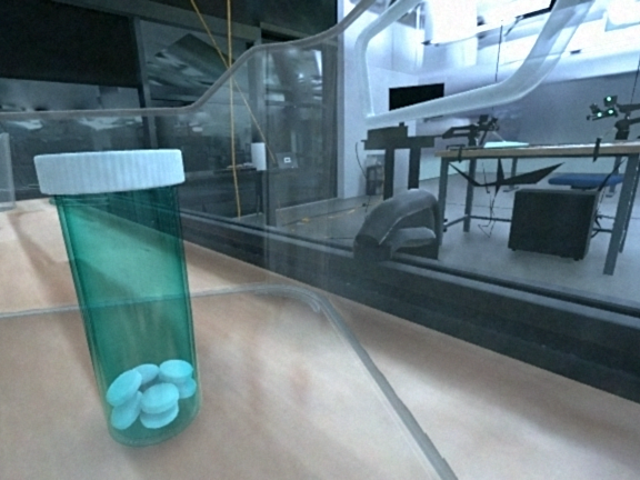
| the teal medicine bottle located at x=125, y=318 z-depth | 5.6 centimeters. |
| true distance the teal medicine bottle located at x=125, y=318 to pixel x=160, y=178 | 2.8 centimeters. |
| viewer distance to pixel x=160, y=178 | 5.5 centimeters. |
